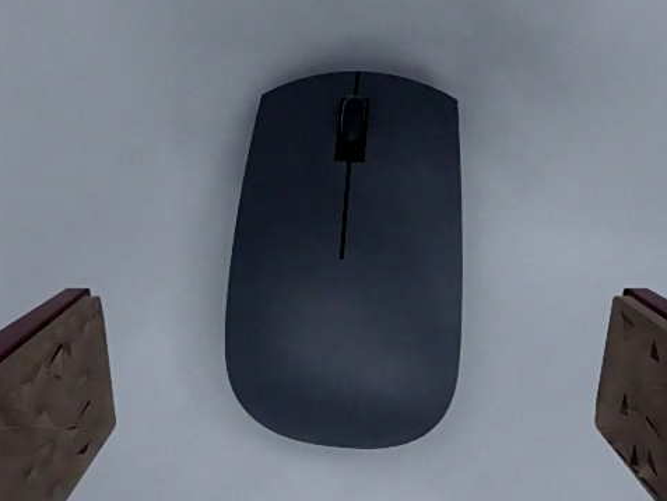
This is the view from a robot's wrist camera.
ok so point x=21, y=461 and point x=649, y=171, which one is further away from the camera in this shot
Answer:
Probably point x=649, y=171.
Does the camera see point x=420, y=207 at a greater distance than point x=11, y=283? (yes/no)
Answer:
no
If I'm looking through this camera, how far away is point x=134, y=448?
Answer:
That's 168 millimeters.
